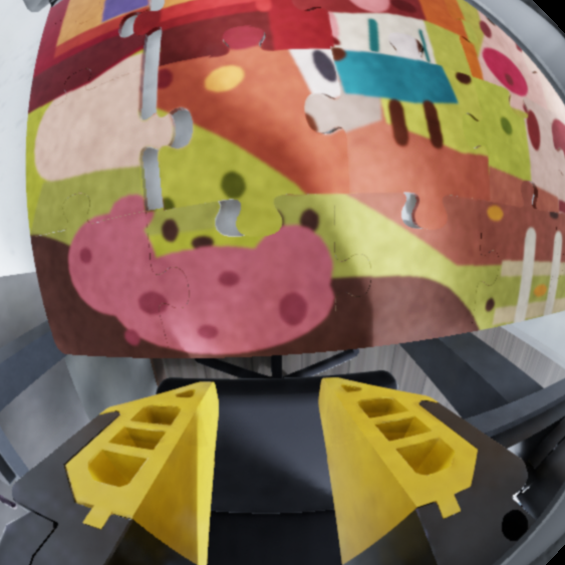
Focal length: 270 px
depth at the farm puzzle board near (x=123, y=268):
71 mm
distance camera to the point at (x=165, y=161):
64 mm
camera-to-point at (x=394, y=364) distance:
934 mm
